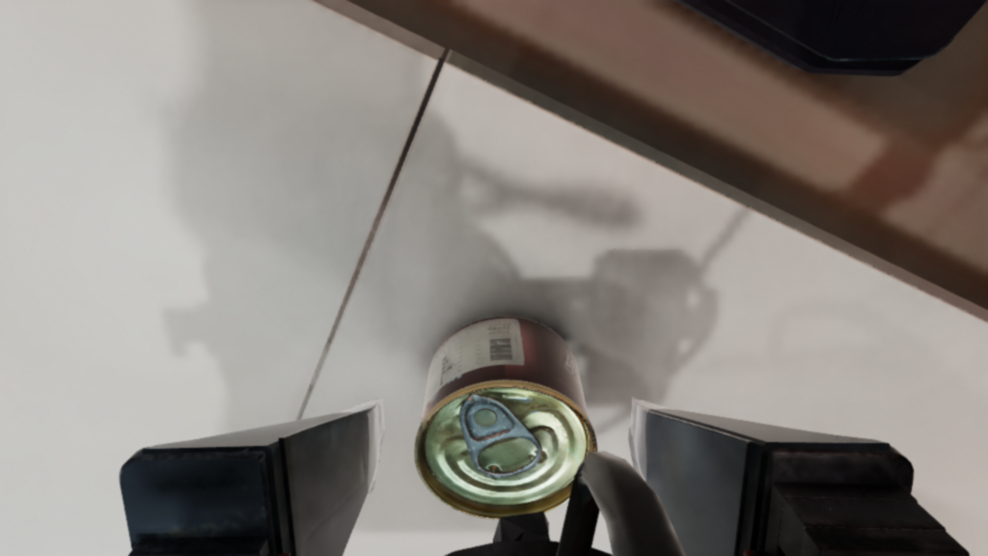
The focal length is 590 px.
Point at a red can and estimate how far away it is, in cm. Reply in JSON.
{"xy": [475, 430], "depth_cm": 17.3}
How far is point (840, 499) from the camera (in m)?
0.11
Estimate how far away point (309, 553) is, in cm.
12.7
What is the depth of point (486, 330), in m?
0.19
